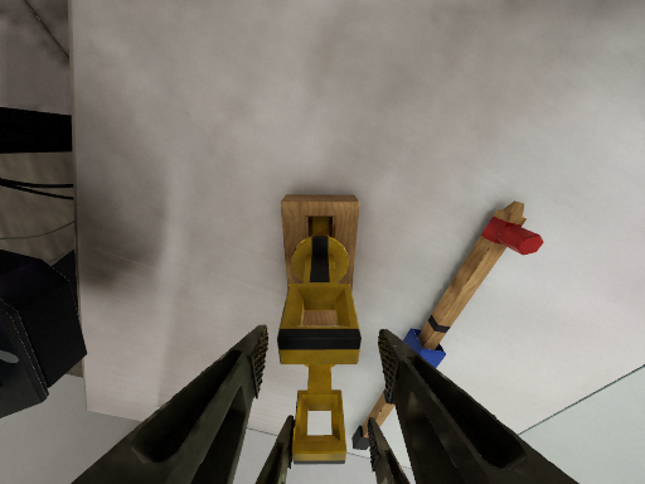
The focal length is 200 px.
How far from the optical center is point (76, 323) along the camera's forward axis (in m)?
0.141

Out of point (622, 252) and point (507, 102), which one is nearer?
point (507, 102)

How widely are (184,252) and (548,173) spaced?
0.352m

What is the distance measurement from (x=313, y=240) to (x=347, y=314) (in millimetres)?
63

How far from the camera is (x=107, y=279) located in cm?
22.3

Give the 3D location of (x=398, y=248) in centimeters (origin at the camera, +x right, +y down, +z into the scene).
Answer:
(7.9, 0.7, 20.9)

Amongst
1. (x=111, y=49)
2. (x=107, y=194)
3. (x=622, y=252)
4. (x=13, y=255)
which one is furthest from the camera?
(x=622, y=252)

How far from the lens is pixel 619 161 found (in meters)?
0.174

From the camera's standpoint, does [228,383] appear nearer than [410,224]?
Yes

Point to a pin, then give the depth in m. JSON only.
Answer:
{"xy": [513, 240], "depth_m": 0.162}

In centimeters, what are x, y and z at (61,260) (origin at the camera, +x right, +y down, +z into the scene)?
(-136.7, 9.5, 105.0)

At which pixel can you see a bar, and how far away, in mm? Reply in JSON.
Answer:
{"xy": [441, 318], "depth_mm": 220}

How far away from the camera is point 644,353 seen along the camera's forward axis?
0.931ft

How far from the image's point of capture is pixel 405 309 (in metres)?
0.245

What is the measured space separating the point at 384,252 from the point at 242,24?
8.32 inches

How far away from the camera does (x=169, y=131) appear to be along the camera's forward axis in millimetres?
161

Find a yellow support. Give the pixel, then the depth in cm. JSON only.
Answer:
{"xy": [320, 255], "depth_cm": 14.8}

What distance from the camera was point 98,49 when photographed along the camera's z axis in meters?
0.140

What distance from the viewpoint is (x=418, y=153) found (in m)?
0.170

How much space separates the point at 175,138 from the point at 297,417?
0.237 m
